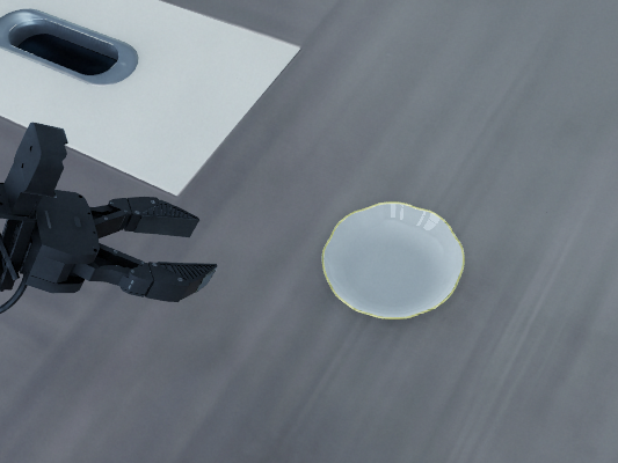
Compute the depth of the bowl at pixel (x=409, y=267) in camera coordinates.
35.9 in
What is the depth value of the grey oblong table insert at pixel (x=34, y=23)?
49.1 in
Depth to the surface at (x=111, y=332), please.
35.4 in
